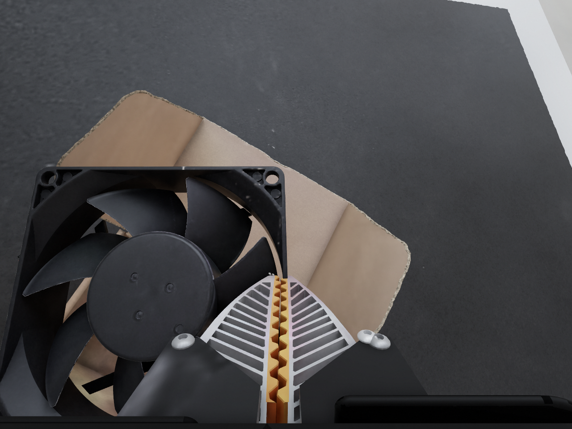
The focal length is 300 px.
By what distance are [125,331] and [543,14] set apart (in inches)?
42.01

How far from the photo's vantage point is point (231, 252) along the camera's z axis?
11.9 cm

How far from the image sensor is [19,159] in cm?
31.8

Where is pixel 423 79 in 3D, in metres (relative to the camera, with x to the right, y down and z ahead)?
(0.244, -0.240, 0.529)

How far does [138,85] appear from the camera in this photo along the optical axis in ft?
1.236

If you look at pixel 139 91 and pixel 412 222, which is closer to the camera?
pixel 139 91

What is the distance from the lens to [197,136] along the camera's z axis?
0.270m

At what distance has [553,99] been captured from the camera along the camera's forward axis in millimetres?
646

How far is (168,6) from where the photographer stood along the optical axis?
41.9 cm

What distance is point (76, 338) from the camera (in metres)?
0.100

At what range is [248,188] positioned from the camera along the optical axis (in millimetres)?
111

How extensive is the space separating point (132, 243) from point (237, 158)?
182 millimetres

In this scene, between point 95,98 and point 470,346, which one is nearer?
point 95,98

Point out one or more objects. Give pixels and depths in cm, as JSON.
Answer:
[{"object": "cooling fan", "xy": [131, 282], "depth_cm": 10.0}]

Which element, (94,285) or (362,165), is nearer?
(94,285)

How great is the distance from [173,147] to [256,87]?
0.730 feet

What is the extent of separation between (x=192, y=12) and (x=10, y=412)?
0.489 metres

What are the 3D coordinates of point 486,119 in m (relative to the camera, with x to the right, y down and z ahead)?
(0.369, -0.174, 0.548)
